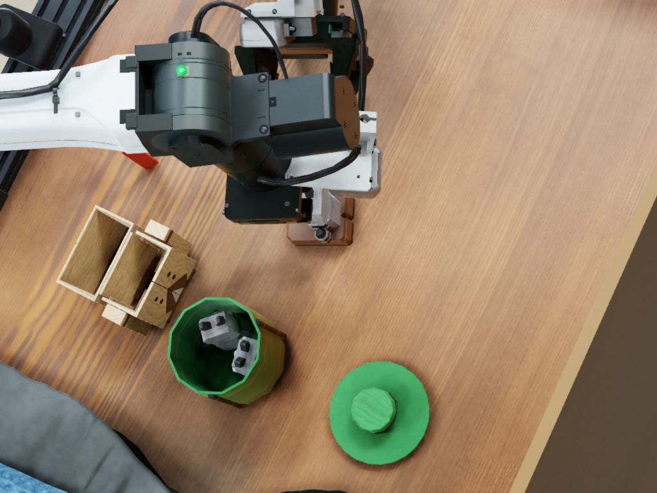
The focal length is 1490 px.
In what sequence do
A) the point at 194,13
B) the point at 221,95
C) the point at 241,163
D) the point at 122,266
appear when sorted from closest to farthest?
the point at 221,95
the point at 241,163
the point at 122,266
the point at 194,13

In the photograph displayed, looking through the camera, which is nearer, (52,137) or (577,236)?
(52,137)

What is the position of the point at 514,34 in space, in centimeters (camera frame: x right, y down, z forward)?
(17.5, -20.0, 140.8)

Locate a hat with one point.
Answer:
(383, 413)

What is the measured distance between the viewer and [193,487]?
1.400m

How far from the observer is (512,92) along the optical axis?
1.395 meters

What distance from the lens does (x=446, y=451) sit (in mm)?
1338

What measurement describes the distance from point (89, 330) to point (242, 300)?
0.162 m

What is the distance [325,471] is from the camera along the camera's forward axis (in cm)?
136.6

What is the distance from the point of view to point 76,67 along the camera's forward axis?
3.525 ft

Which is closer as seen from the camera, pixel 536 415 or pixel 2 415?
pixel 536 415

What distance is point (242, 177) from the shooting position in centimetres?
118.1

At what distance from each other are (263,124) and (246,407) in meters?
0.390

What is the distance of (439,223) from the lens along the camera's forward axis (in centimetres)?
138.7

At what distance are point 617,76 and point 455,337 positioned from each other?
0.928 ft

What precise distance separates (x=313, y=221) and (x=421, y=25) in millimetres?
233

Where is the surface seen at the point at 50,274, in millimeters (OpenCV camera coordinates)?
(-279, 28, 1494)

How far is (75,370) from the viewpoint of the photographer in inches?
57.58
